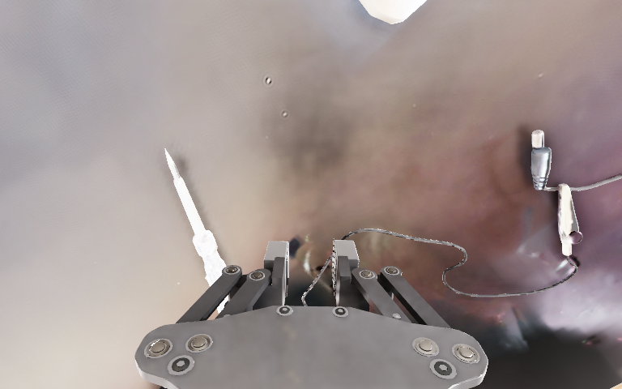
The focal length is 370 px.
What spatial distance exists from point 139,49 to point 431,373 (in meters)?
0.181

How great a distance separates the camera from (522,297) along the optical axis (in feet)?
0.783

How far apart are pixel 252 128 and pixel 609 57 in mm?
178

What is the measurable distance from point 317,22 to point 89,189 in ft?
0.500

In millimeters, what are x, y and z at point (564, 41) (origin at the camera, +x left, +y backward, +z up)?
(-121, -177, 73)

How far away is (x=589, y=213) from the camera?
214mm

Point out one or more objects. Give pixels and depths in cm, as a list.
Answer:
- clear tester screwdriver [215, 264]: 21.6 cm
- clip wire [569, 229]: 20.7 cm
- power cord [539, 171]: 19.3 cm

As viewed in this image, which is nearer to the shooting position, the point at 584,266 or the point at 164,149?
the point at 164,149

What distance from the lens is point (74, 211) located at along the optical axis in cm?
21.4

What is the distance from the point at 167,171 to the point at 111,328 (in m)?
0.124

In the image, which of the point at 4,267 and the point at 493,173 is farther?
the point at 4,267

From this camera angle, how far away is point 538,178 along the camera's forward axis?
197mm

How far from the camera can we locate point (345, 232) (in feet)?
0.720

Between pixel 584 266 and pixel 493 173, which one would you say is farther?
pixel 584 266

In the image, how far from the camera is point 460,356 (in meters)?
0.095

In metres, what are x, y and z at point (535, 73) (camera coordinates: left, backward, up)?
(-0.110, -0.183, 0.059)

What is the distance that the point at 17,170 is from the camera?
8.03 inches

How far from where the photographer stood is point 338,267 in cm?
14.3
